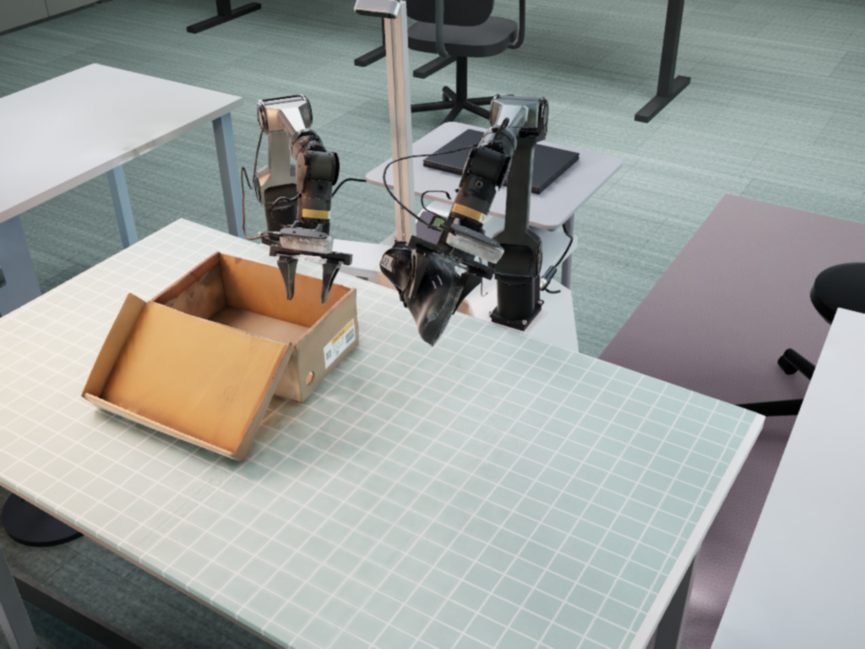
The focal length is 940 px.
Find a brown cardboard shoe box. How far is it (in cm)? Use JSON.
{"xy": [219, 374], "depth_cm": 161.3}
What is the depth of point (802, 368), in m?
2.835
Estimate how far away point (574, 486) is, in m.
1.486
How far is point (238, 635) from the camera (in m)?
2.163
